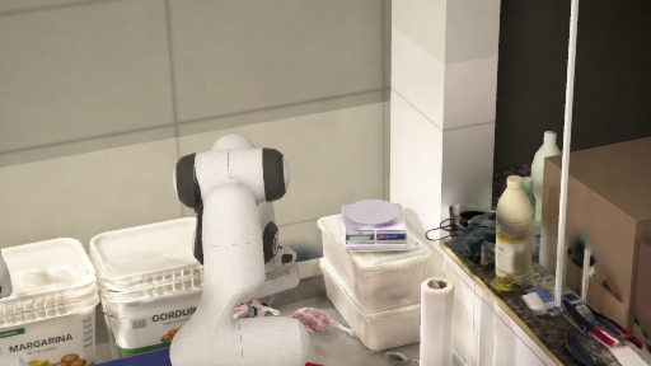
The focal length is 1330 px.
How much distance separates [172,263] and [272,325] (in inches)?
26.56

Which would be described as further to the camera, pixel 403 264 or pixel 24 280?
pixel 403 264

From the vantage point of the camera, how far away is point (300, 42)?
3.263 metres

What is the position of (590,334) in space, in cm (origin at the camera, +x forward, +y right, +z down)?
(283.9, 56.5, 32.4)

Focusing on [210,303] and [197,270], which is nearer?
[210,303]

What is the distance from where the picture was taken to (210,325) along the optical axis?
2.385 meters

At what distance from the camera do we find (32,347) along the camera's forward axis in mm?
2990

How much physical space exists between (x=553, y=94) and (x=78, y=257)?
4.494 feet

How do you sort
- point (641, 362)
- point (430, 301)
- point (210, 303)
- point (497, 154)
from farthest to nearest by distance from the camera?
point (497, 154) → point (430, 301) → point (641, 362) → point (210, 303)

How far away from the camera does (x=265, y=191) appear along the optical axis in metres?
2.481

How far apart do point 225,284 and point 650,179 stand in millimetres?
1045

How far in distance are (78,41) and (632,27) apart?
59.94 inches

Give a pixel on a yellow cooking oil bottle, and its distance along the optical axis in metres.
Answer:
[514,245], 2.977 metres

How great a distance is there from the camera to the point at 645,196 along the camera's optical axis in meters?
2.829

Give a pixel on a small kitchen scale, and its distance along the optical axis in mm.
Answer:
[371,230], 3258 mm

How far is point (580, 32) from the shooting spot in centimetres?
357.0

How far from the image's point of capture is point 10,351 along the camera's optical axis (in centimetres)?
297.3

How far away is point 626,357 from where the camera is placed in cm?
274.9

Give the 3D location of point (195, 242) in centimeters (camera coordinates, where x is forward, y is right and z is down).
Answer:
(285.0, -27.9, 12.7)
